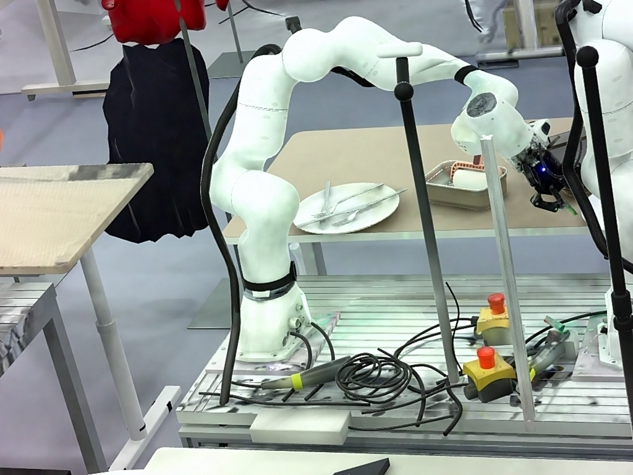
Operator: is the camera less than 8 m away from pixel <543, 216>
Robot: Yes.
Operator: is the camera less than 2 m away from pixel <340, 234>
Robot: No.
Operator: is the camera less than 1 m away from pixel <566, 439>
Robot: No.
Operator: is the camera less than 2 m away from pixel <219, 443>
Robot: No.
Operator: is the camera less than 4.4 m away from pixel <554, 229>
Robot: Yes.
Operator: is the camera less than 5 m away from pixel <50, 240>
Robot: Yes.
